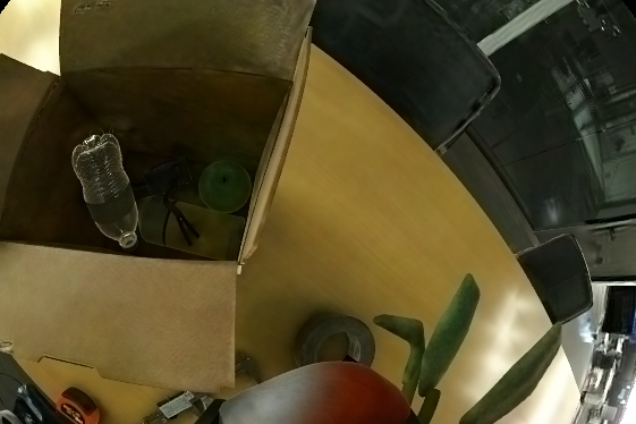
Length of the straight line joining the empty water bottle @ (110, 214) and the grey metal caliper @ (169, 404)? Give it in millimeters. Roughly 304 millimeters
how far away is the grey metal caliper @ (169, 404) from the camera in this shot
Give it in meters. Roughly 0.326 meters
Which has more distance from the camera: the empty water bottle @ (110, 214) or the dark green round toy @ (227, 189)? The dark green round toy
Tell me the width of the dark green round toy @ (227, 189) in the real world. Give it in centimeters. Roughly 7.2 centimeters
